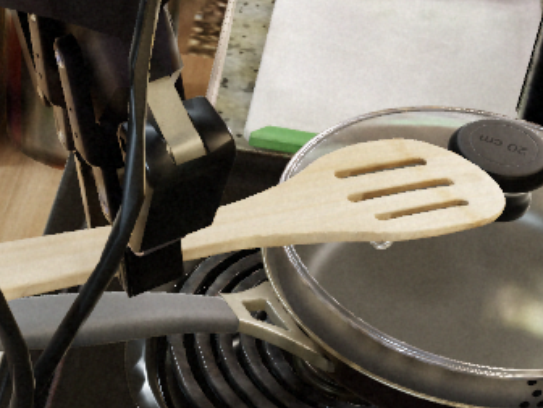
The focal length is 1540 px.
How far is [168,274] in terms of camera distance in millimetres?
520

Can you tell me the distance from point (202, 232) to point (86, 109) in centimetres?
9.6

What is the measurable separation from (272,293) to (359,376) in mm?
64

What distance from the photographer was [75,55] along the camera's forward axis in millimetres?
447

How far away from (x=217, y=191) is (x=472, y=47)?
28.25 inches

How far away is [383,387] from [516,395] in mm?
60

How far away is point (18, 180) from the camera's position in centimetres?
238.1

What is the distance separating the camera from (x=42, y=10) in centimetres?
42.1

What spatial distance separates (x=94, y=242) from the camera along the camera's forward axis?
0.53 metres

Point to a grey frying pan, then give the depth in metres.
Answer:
(131, 316), 0.661 metres

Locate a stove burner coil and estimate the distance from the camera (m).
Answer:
[312, 391], 0.741 m

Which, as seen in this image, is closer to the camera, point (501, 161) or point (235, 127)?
point (501, 161)

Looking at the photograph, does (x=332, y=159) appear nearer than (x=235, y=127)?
Yes

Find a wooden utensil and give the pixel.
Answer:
(482, 201)

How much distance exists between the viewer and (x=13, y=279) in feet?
1.64

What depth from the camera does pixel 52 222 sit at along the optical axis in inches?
32.80

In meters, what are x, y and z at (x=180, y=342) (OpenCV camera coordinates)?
(-0.045, 0.068, 0.757)

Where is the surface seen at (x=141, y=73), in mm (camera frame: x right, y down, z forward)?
(-30, -30, 359)

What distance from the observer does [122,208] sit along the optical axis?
1.172 feet

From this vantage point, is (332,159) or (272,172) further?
(272,172)
